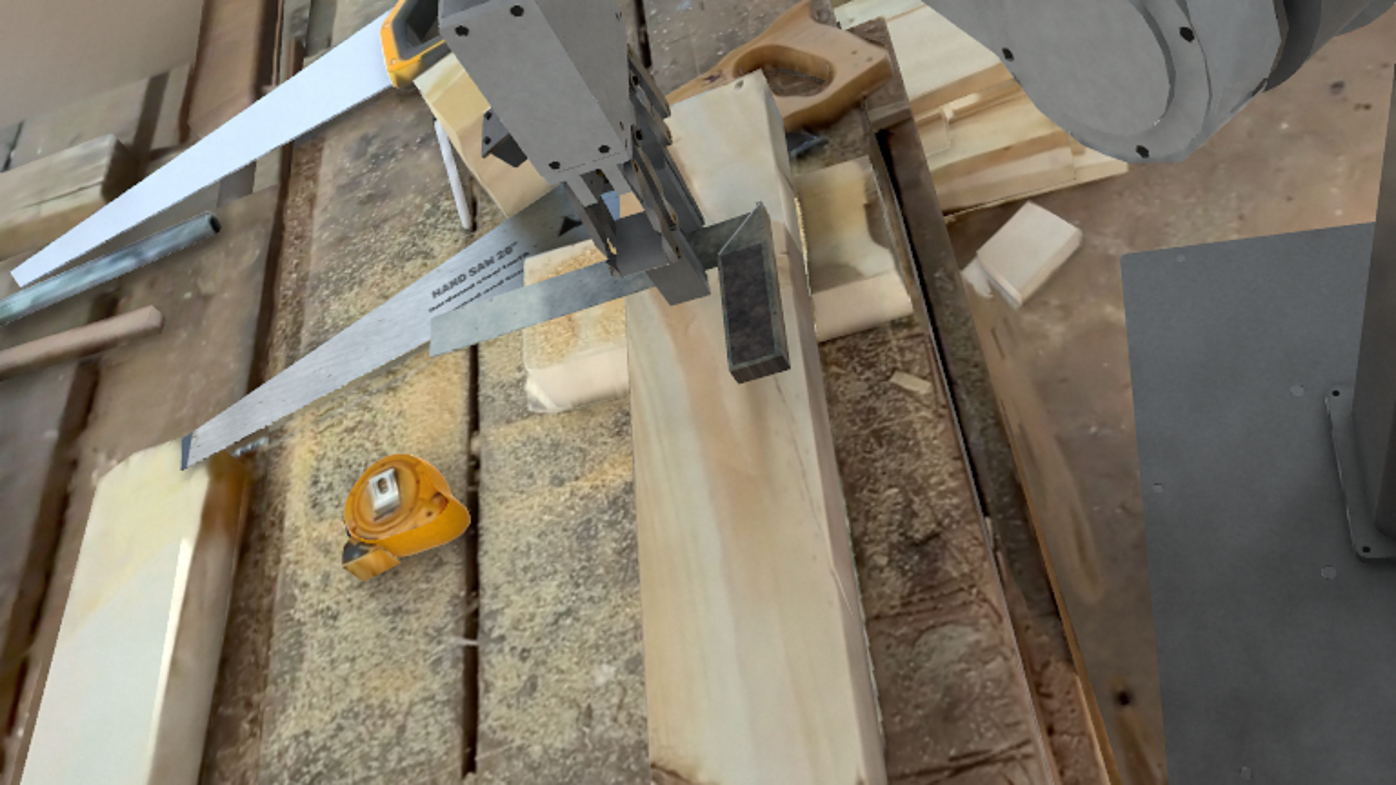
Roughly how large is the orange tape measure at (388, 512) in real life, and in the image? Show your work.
Physical size ≈ 6.9 cm
Edges: (347, 532), (448, 485)
Apparent size = √((448 - 347)² + (532 - 485)²) = 111 px
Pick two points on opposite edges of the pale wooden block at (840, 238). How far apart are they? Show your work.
Physical size ≈ 10.6 cm
Edges: (822, 169), (865, 328)
Apparent size = √((865 - 822)² + (328 - 169)²) = 165 px
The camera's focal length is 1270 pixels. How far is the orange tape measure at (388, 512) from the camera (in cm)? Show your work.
Distance = focal length · physical size / apparent size = 1270 · 6.9 / 111 = 78.9 cm
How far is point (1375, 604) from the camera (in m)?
1.07
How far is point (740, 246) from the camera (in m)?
0.64
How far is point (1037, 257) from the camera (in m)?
1.86
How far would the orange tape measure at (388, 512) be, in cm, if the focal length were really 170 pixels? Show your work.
Distance = focal length · physical size / apparent size = 170 · 6.9 / 111 = 10.6 cm
